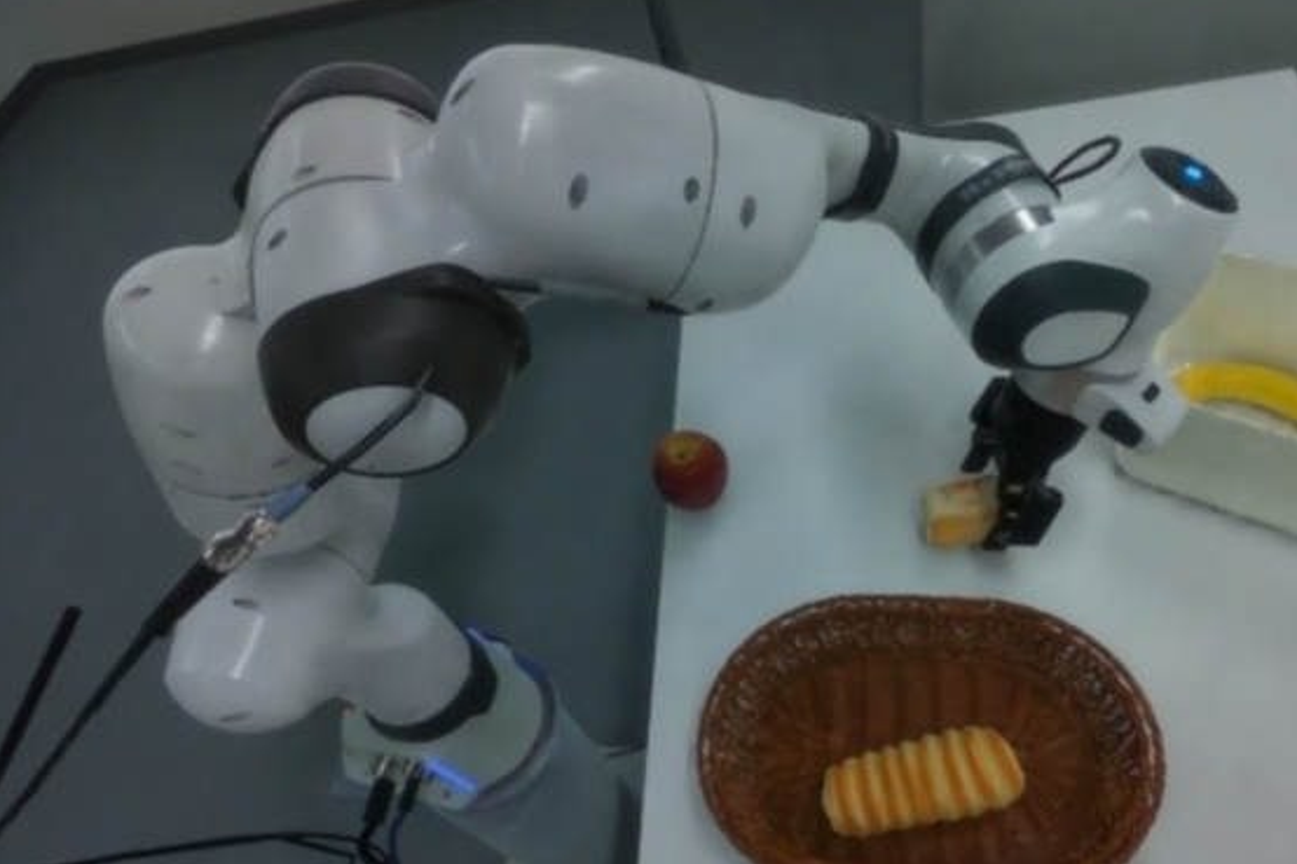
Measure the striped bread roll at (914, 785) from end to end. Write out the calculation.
Actual size ~ 15.0 cm
Opposite edges: (826, 810), (1016, 758)
Size in pixels = sqrt((1016 - 826)**2 + (810 - 758)**2) = 197 px
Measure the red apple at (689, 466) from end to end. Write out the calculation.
Actual size ~ 8.1 cm
Opposite edges: (689, 431), (689, 512)
Size in pixels = 512 - 431 = 81 px
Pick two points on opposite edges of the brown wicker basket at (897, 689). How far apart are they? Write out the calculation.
Actual size ~ 34.6 cm
Opposite edges: (698, 732), (1165, 770)
Size in pixels = sqrt((1165 - 698)**2 + (770 - 732)**2) = 469 px
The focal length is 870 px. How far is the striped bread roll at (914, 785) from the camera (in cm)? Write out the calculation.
Depth = focal length * actual size / size in pixels = 870 * 15.0 / 197 = 66.2 cm
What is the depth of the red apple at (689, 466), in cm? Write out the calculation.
Depth = focal length * actual size / size in pixels = 870 * 8.1 / 81 = 87.0 cm
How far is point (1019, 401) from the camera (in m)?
0.676
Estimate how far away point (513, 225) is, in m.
0.378
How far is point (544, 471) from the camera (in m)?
2.017
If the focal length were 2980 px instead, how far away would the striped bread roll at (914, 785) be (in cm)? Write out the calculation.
Depth = focal length * actual size / size in pixels = 2980 * 15.0 / 197 = 226.9 cm
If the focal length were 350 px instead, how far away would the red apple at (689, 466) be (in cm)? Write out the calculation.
Depth = focal length * actual size / size in pixels = 350 * 8.1 / 81 = 35.0 cm
